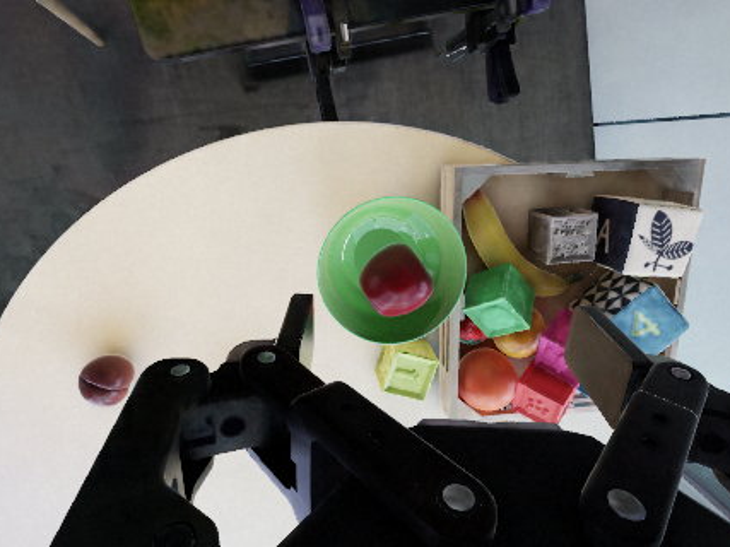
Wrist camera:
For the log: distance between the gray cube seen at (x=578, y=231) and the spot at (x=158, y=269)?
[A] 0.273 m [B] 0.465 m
B
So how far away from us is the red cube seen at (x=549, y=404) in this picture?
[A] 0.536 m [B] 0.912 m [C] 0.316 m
A
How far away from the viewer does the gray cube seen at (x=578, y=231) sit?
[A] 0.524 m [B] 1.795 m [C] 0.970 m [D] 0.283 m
A
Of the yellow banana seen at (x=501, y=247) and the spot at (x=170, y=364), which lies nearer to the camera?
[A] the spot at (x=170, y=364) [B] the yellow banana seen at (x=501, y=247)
A
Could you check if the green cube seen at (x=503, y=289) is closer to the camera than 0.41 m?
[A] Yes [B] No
B
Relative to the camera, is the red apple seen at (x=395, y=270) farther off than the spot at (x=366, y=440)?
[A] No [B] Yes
B
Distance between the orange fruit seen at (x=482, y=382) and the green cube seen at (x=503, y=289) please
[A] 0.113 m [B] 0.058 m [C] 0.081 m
A
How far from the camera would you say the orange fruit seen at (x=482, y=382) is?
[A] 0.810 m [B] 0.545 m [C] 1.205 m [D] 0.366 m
B
